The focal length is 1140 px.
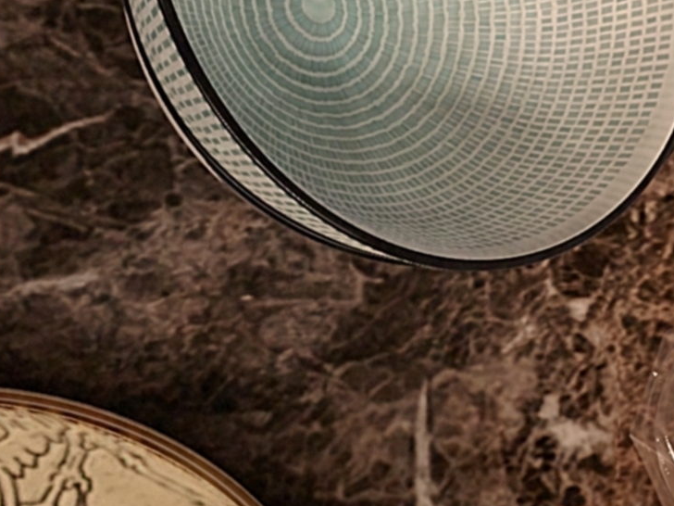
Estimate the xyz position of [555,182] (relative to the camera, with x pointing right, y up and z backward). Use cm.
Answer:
(4.0, 1.3, -21.1)

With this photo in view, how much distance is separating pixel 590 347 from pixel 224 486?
0.315ft

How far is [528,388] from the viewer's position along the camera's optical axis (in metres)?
0.275

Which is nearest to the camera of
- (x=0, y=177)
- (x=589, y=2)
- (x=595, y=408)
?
(x=589, y=2)

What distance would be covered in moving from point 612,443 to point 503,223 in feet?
0.325

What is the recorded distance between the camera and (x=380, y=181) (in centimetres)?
21.6

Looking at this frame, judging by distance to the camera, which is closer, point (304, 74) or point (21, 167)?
point (304, 74)

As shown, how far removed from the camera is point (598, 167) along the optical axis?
20.9cm

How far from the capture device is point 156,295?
26.0 centimetres

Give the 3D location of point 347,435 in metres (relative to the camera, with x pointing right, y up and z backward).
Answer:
(0.002, -0.043, -0.269)

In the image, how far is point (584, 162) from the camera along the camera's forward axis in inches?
8.35

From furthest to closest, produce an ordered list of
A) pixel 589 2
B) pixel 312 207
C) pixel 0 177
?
pixel 0 177, pixel 589 2, pixel 312 207

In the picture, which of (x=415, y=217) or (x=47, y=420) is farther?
(x=47, y=420)

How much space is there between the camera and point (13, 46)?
0.826 feet

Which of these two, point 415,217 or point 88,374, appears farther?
point 88,374

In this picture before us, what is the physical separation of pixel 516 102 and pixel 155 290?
92 millimetres

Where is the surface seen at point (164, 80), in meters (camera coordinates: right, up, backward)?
(-0.027, 0.027, -0.175)

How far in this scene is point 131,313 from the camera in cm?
25.9

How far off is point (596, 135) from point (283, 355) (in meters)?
0.091

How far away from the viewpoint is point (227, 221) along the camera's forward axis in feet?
0.857

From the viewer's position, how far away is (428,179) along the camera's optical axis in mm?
219

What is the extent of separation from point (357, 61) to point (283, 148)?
0.034 metres

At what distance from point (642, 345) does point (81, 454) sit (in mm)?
135
